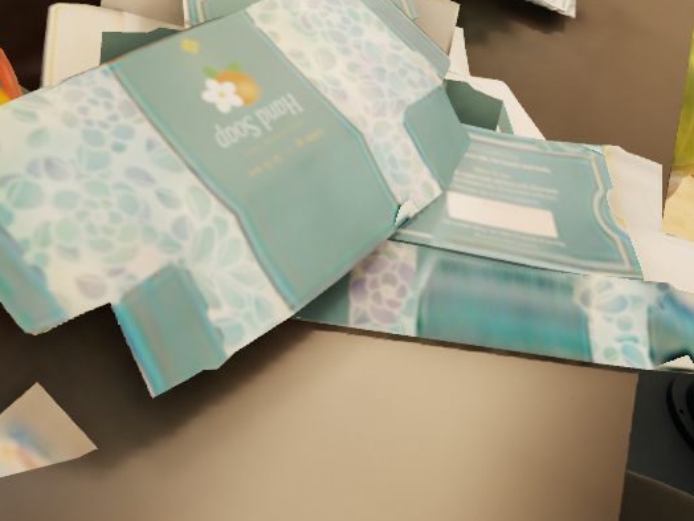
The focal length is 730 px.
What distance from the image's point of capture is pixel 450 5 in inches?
9.97

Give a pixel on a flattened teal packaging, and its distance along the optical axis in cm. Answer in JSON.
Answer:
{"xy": [450, 269], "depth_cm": 18.7}

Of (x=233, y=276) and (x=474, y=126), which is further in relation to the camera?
(x=474, y=126)

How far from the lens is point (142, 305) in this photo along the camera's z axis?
130 mm

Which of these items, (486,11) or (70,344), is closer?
(70,344)

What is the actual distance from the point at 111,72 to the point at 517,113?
6.76 inches

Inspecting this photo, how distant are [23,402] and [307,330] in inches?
2.62

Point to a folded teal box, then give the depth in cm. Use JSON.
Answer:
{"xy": [110, 196], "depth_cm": 13.6}

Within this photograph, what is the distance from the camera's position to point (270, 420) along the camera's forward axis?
150 millimetres

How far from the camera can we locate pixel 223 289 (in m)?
0.143

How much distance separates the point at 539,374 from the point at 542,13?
0.243 m

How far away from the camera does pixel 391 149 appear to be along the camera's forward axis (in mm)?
187

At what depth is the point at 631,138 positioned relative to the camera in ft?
0.981

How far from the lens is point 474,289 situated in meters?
0.188

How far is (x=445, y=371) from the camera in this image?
0.177m

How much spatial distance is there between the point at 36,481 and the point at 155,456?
0.022 metres

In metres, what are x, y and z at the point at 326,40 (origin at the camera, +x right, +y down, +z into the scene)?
(-0.006, -0.059, 0.193)

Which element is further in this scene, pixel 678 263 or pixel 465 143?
pixel 678 263

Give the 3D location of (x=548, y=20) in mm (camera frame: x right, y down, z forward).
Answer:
(96, -117, 368)
